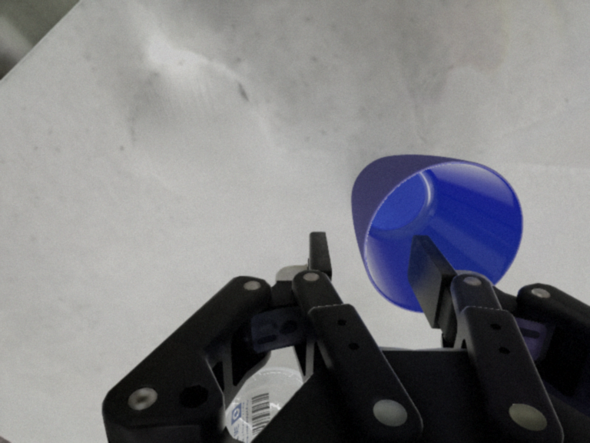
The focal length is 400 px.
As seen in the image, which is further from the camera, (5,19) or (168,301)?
(5,19)

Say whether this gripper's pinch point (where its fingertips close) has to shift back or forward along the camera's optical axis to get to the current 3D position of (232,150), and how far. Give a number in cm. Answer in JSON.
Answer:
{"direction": "forward", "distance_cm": 6.7}

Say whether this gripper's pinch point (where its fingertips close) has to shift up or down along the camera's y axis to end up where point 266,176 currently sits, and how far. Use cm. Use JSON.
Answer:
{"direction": "up", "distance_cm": 4.1}

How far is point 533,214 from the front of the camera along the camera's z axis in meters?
0.28

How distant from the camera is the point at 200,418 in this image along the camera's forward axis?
77mm

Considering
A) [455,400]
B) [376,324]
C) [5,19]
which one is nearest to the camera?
[455,400]

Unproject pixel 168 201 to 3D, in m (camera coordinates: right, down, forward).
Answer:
(-0.078, -0.012, 0.247)

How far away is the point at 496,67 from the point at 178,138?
193 mm

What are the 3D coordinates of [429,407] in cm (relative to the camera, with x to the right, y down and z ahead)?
(2.8, 3.8, 8.3)

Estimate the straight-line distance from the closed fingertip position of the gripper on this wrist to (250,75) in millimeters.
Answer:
122

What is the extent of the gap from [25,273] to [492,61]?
0.31 meters

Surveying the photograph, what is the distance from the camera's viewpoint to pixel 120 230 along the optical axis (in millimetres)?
250

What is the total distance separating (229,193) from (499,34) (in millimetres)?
184

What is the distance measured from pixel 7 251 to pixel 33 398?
0.12m

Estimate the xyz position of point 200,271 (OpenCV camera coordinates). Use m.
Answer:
(-0.062, 0.033, 0.266)

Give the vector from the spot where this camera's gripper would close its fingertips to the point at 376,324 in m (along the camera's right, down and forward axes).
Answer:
(0.030, 0.063, 0.123)

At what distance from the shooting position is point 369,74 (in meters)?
0.23

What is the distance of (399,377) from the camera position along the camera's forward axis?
0.299 ft

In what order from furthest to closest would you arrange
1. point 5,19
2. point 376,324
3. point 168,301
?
point 5,19
point 376,324
point 168,301

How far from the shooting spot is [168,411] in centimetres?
7.8

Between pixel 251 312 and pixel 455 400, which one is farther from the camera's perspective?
pixel 251 312

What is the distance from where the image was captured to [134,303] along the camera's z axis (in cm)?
26.9

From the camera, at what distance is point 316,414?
0.08m

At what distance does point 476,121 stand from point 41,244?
280 millimetres

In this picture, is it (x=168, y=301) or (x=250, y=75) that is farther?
(x=168, y=301)

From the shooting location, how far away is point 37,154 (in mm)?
229

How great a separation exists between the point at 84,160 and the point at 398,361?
21.2 centimetres
